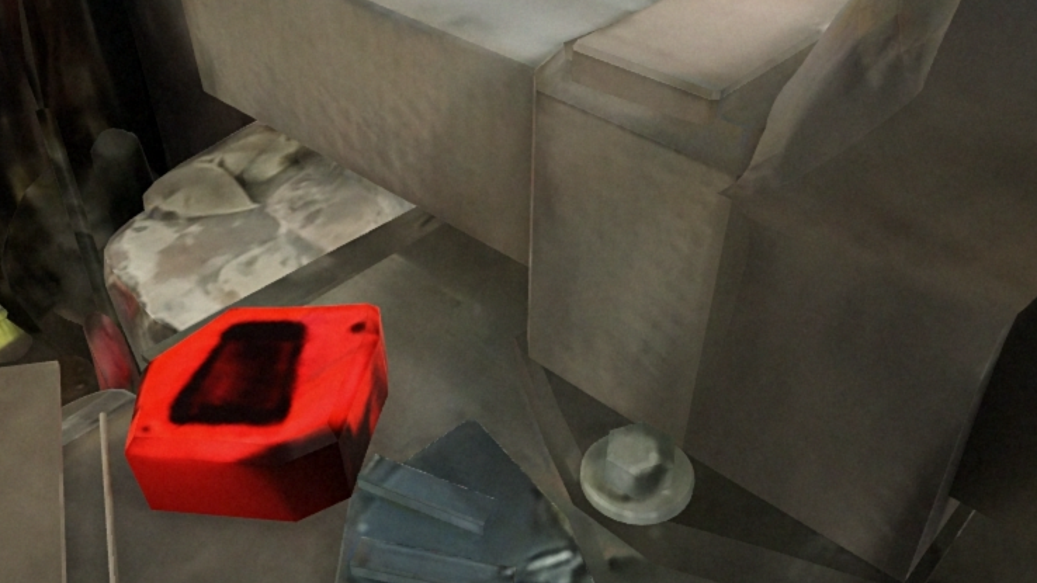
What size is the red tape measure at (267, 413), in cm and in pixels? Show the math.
Real size: about 6.9 cm
Edge pixels: (133, 413), (380, 413)
Size in pixels = 380 - 133 = 247 px
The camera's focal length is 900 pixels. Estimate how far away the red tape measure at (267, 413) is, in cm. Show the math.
Distance = focal length * real size / size in pixels = 900 * 6.9 / 247 = 25.1 cm
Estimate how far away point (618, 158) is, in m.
0.222
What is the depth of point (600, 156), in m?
0.226
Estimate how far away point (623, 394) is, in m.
0.268
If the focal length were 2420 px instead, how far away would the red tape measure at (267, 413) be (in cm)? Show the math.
Distance = focal length * real size / size in pixels = 2420 * 6.9 / 247 = 67.6 cm
